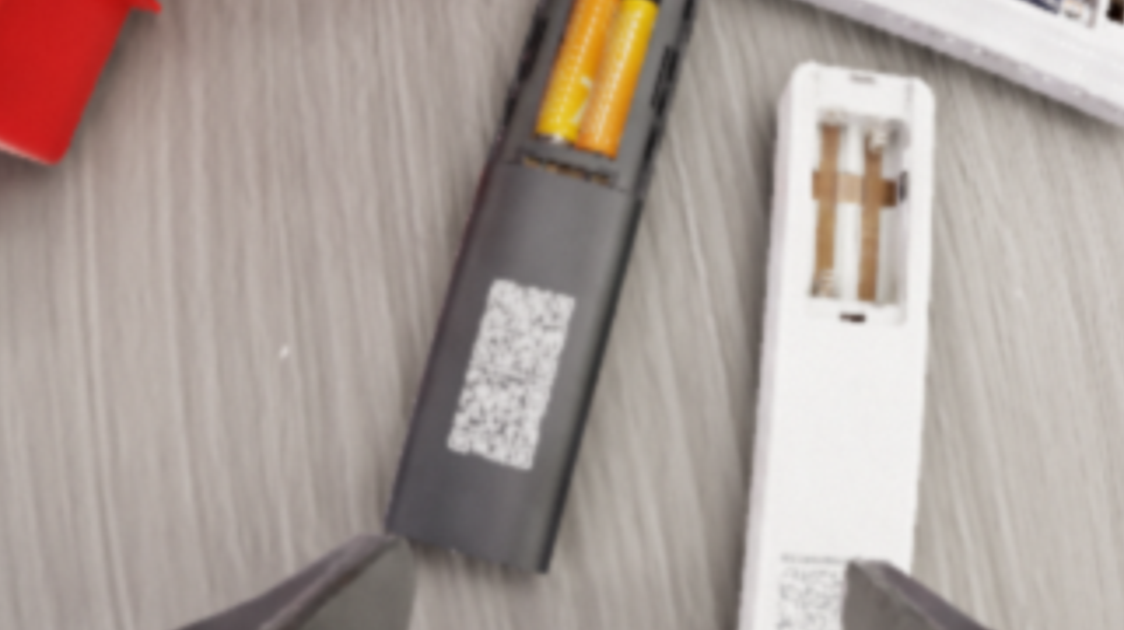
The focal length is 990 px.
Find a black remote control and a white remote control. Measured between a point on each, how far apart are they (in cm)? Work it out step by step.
Black remote control: pixel (467, 432), depth ≈ 21.7 cm
White remote control: pixel (877, 292), depth ≈ 23.1 cm
Gap in the image plane ≈ 10.0 cm
Depth gap = 23.1 - 21.7 = 1.4 cm
Straight-line distance = √(gap in the image plane² + depth gap²) = √(10.0² + 1.4²) = 10.1 cm
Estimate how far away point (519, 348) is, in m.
0.220
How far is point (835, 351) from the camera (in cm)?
21.6
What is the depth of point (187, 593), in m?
0.223
